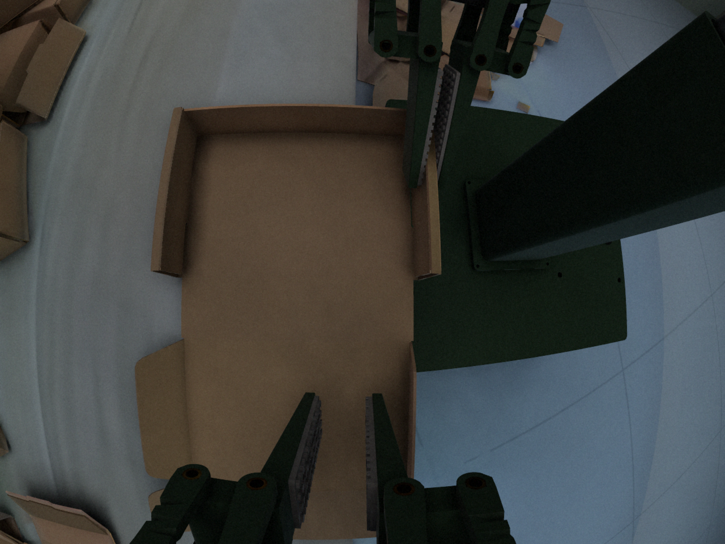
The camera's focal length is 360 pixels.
[request] Of the two, the spot at pixel 62,393 and the spot at pixel 504,151, which one is farther back?
[reply] The spot at pixel 504,151.
[request] how far away is the spot at pixel 287,270 from the camera in this shot
I need it in centimetres. Write numbers in words.
[reply] Twenty-one centimetres.
[request] Depth to the spot at pixel 225,225, please. I need it in centimetres. Write numbers in words.
[reply] Twenty-one centimetres.
[request] Is the gap between the camera and the spot at pixel 203,8 smaller than 50 centimetres? (yes/no)
[reply] Yes.
[request] I'm checking: the spot at pixel 457,209 further than 200 centimetres from the camera? (yes/no)
[reply] No.
[request] Estimate depth: the spot at pixel 98,492. I need it in centimetres. Write numbers in words.
[reply] Eighteen centimetres.
